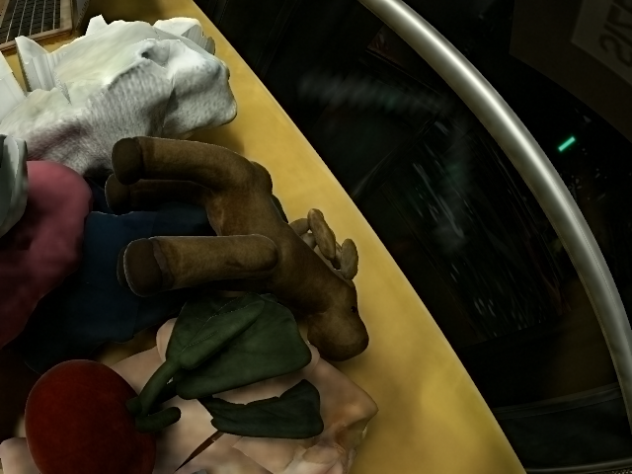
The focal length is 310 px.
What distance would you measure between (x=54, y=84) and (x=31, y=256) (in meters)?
0.141

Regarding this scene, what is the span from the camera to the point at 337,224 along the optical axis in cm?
32.9

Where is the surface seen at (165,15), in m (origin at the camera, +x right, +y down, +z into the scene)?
(-0.242, -0.356, 0.374)

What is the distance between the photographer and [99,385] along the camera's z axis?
0.356ft

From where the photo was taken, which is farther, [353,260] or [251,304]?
[353,260]

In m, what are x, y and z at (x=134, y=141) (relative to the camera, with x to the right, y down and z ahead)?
(-0.102, -0.054, 0.151)

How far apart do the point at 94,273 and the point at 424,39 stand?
36.5 centimetres

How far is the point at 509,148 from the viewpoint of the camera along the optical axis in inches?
10.46

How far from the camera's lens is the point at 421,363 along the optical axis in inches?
11.68

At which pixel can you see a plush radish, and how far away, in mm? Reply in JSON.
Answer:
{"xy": [89, 433], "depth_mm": 88}

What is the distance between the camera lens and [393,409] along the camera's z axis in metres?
0.259

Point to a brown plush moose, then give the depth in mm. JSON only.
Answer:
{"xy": [150, 177], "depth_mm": 165}

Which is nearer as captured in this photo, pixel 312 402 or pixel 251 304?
pixel 312 402

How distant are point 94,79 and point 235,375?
0.644 ft

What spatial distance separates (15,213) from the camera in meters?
0.103

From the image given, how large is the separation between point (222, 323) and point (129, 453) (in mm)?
88

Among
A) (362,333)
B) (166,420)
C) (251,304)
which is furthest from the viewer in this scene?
(362,333)

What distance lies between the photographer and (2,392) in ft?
0.397

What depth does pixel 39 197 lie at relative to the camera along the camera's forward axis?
0.408 feet
